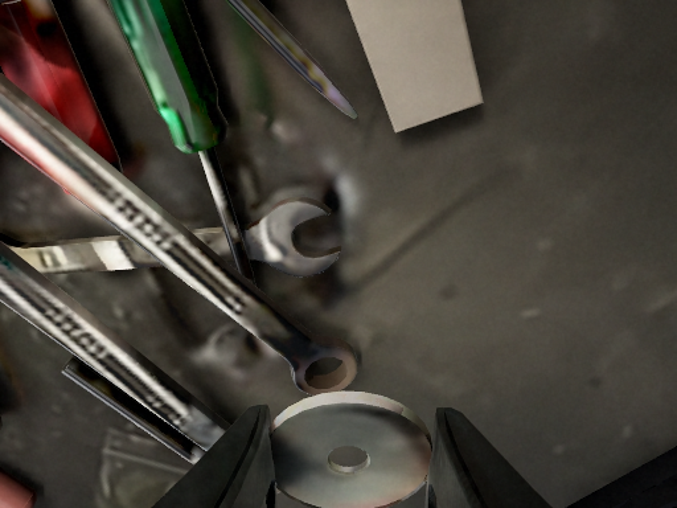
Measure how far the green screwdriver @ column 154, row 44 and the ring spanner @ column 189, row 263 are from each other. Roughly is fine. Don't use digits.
Six centimetres.
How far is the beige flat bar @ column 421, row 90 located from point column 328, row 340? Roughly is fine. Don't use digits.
Nine centimetres.
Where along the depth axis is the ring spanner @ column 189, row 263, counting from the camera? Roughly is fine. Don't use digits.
Seventeen centimetres.
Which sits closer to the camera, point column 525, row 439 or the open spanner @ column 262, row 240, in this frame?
The open spanner @ column 262, row 240.
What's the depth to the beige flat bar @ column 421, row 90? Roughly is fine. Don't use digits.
Fifteen centimetres.
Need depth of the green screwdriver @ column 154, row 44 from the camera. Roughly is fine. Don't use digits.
Fourteen centimetres.
